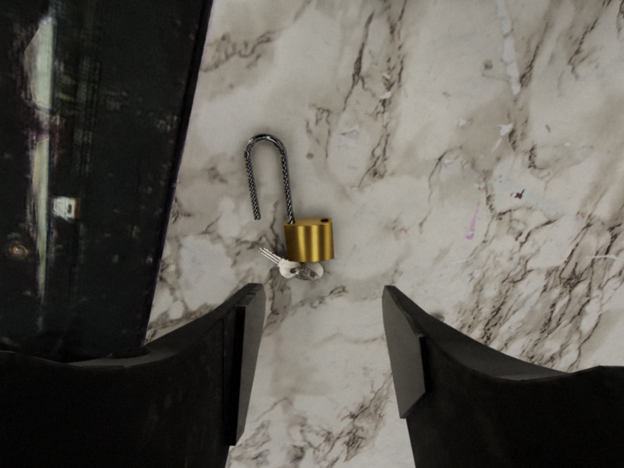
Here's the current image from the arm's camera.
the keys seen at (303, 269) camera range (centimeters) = 20.7
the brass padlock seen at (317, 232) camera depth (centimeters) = 19.3
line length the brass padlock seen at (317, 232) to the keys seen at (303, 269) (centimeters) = 3.0
